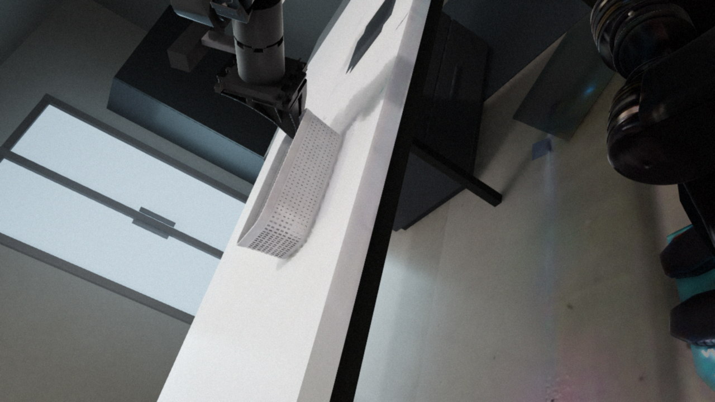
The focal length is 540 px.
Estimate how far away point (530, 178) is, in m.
1.695
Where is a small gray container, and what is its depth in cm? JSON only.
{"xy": [294, 184], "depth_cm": 62.0}
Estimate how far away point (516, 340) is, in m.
1.388
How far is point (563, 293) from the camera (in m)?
1.318
